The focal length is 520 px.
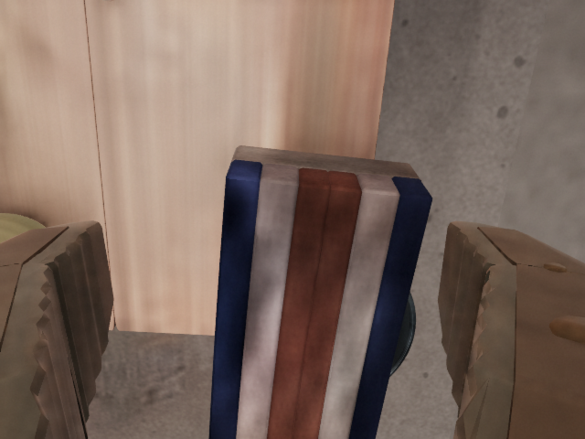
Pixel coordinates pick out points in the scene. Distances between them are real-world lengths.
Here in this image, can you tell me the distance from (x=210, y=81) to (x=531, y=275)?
21.9 cm

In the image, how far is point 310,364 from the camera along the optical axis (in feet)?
0.536

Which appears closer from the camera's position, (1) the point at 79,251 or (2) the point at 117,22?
(1) the point at 79,251

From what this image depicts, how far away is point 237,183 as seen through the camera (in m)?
0.139

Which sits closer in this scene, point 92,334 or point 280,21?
point 92,334

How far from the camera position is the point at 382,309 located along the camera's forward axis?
0.510ft

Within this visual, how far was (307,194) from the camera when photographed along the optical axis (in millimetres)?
140

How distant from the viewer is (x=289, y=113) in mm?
270

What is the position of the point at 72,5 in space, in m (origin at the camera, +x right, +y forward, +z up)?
(-0.106, 0.249, 0.103)

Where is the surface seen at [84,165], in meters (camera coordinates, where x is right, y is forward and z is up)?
(-0.113, 0.281, 0.029)

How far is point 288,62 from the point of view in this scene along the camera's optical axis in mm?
260

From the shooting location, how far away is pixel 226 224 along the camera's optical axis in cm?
14.4

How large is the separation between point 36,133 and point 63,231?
0.205 m

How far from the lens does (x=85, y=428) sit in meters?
0.091

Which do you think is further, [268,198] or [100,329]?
[268,198]

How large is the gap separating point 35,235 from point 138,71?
7.33 inches

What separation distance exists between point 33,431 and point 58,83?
0.841 feet
